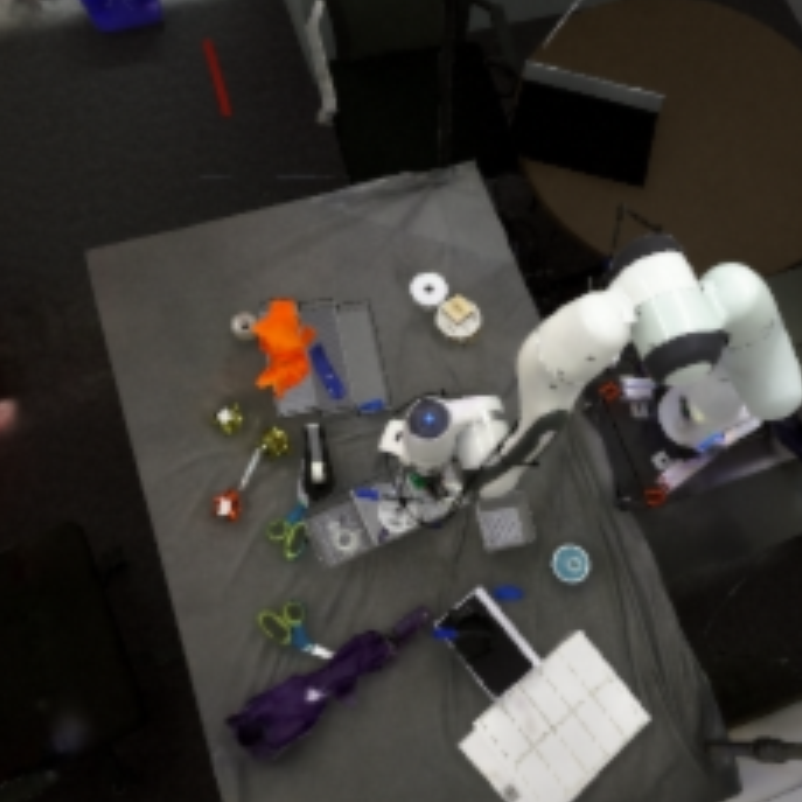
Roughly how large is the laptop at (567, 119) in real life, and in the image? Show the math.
Physical size ≈ 35.3 cm
Opposite edges: (515, 107), (650, 140)
Apparent size = √((650 - 515)² + (140 - 107)²) = 139 px
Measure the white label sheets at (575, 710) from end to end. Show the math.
Physical size ≈ 27.8 cm
Opposite edges: (507, 771), (616, 675)
Apparent size = √((616 - 507)² + (771 - 675)²) = 145 px
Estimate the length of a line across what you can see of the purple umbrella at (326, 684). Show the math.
Physical size ≈ 40.5 cm
Opposite edges: (238, 743), (430, 616)
Apparent size = √((430 - 238)² + (743 - 616)²) = 230 px
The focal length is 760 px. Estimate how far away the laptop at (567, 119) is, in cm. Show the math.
Depth = focal length · physical size / apparent size = 760 · 35.3 / 139 = 193.0 cm
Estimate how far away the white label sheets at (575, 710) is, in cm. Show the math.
Depth = focal length · physical size / apparent size = 760 · 27.8 / 145 = 145.7 cm
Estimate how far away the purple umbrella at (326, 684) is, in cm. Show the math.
Depth = focal length · physical size / apparent size = 760 · 40.5 / 230 = 133.8 cm
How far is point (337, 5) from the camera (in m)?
2.037
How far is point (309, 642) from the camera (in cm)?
146.7
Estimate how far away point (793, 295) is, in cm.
183.1
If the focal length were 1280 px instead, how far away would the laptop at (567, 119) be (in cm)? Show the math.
Depth = focal length · physical size / apparent size = 1280 · 35.3 / 139 = 325.1 cm
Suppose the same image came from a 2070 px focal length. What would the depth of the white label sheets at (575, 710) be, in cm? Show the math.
Depth = focal length · physical size / apparent size = 2070 · 27.8 / 145 = 396.9 cm
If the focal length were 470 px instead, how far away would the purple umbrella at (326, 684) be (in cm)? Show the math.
Depth = focal length · physical size / apparent size = 470 · 40.5 / 230 = 82.8 cm
